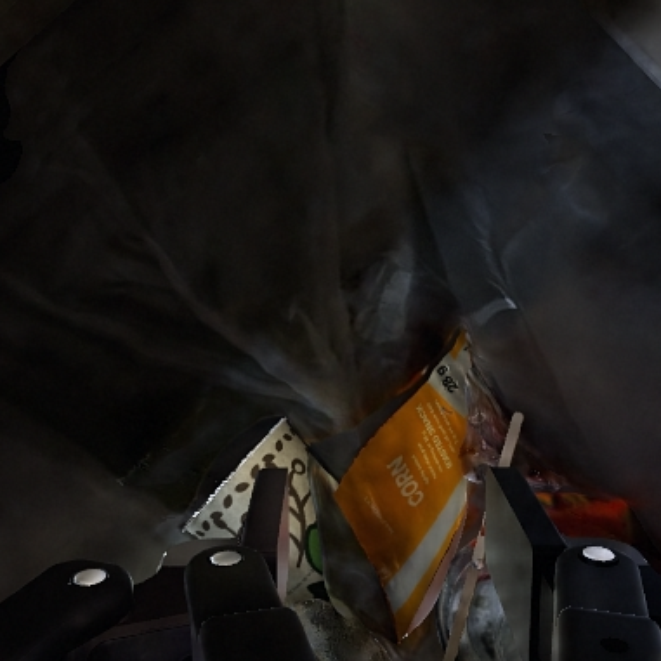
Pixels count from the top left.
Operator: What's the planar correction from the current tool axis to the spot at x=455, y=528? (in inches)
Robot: 2.0 in right; 4.4 in down
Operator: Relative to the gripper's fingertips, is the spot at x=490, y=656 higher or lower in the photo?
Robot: Lower
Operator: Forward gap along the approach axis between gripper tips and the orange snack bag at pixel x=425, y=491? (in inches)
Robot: 8.5 in
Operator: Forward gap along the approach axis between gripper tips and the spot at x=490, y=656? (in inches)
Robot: 8.0 in
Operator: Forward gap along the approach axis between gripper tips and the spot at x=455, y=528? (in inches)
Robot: 8.9 in
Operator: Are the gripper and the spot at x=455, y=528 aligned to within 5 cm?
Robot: No
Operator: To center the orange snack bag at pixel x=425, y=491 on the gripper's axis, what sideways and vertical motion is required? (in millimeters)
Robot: 34 mm right; 87 mm down
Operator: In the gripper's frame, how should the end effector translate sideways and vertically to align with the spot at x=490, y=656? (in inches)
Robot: 2.6 in right; 6.6 in down
